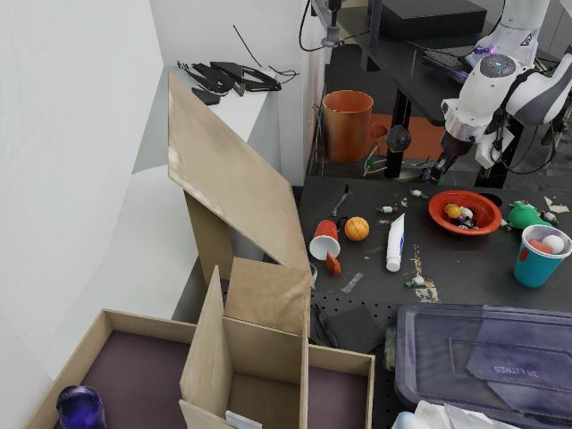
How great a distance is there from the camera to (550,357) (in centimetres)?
66.5

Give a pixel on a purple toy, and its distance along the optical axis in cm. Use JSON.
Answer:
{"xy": [72, 399], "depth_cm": 49.7}

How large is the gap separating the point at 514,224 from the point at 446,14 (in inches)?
38.65

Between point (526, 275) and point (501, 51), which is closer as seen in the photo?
point (526, 275)

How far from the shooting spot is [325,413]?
0.539m

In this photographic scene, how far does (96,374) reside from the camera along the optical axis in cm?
59.0

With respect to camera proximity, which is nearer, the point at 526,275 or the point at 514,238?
the point at 526,275

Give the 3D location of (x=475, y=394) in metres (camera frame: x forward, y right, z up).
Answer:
(0.593, 0.271, -0.257)

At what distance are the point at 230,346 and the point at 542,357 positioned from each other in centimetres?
50.4

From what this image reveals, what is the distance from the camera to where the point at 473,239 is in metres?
1.061

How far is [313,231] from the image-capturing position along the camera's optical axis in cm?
110.2

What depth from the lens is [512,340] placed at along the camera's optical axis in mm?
697

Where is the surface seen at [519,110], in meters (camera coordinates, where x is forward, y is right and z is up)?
(0.893, 0.502, 0.224)

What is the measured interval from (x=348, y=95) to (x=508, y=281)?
193.7cm

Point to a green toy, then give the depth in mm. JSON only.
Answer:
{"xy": [521, 212], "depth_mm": 1055}

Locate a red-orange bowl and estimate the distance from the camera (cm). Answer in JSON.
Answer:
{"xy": [492, 217], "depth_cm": 106.2}

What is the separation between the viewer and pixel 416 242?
1.060 m

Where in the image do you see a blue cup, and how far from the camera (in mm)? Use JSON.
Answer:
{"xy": [539, 273], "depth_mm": 895}

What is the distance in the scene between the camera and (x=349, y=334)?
763 mm

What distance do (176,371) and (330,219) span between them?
649 millimetres

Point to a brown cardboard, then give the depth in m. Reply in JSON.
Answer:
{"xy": [245, 178], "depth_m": 1.001}

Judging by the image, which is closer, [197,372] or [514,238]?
[197,372]
